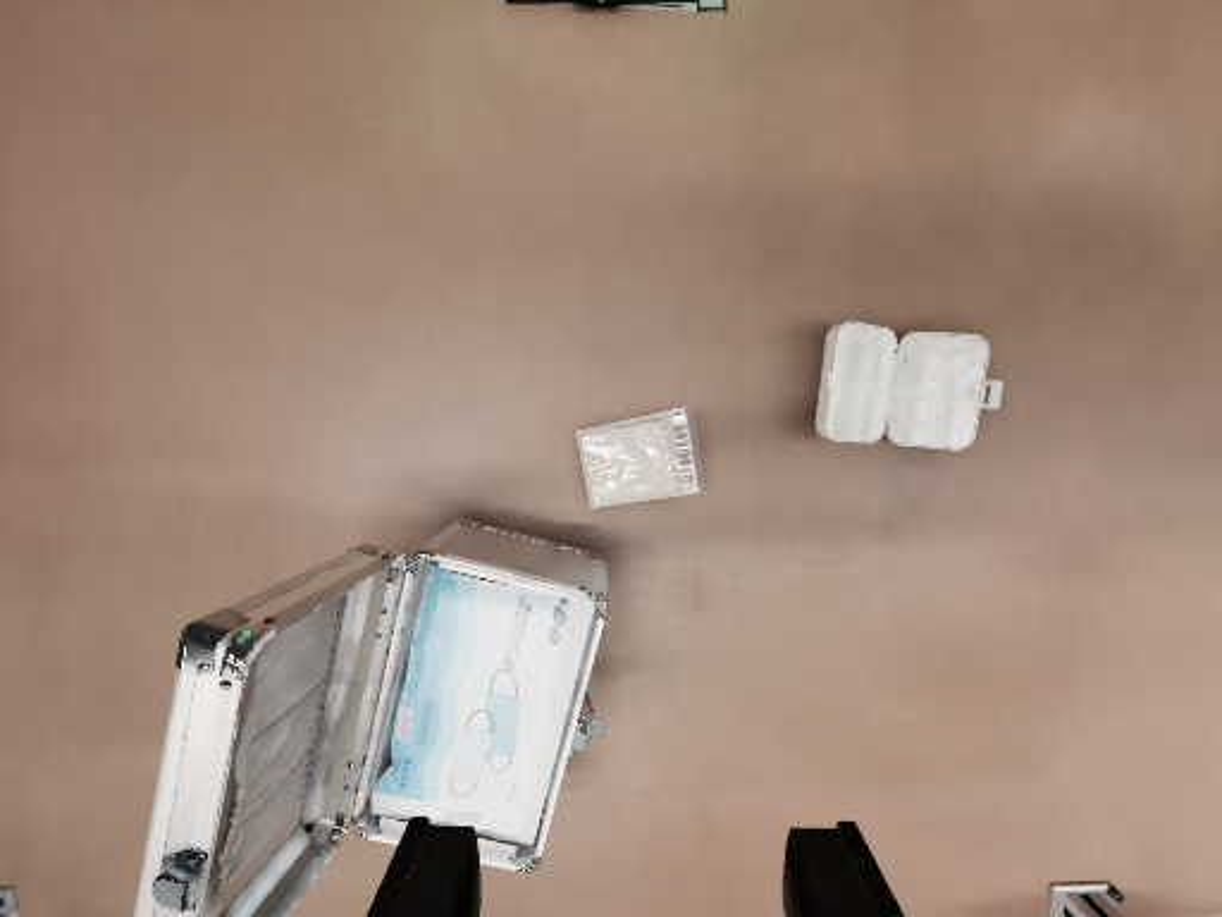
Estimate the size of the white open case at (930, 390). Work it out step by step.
True size ≈ 16.6 cm
Endpoints: (821, 379), (999, 397)
Apparent size = √((999 − 821)² + (397 − 379)²) = 179 px
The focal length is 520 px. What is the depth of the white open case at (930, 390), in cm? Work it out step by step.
Distance from the camera = focal length × true size / apparent size = 520 × 16.6 / 179 = 48.2 cm
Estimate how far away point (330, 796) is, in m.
0.420
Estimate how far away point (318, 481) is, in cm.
51.9
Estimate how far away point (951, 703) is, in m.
0.557
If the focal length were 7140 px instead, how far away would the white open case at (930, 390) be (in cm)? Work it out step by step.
Distance from the camera = focal length × true size / apparent size = 7140 × 16.6 / 179 = 662.1 cm
